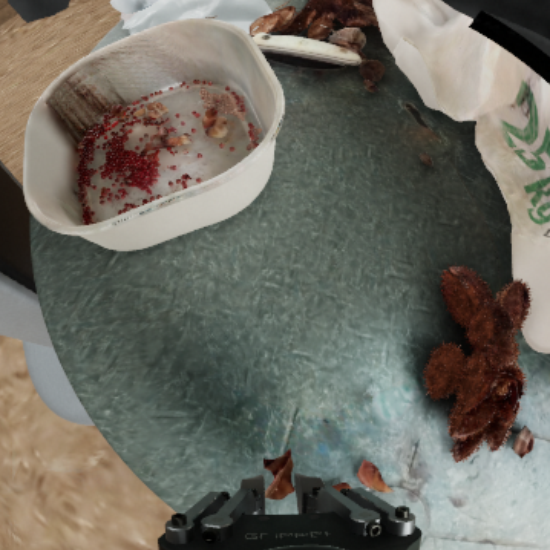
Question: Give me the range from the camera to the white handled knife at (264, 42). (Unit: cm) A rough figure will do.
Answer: About 34 centimetres

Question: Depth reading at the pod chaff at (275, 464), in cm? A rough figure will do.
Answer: About 20 centimetres

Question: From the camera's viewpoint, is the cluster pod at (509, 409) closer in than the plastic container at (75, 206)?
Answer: Yes

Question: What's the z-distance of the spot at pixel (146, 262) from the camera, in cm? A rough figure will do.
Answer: About 29 centimetres

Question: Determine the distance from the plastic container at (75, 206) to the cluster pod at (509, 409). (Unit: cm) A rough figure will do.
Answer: About 40 centimetres

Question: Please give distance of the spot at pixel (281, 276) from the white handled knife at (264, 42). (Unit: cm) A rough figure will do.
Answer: About 27 centimetres

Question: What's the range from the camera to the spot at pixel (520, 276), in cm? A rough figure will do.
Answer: About 24 centimetres

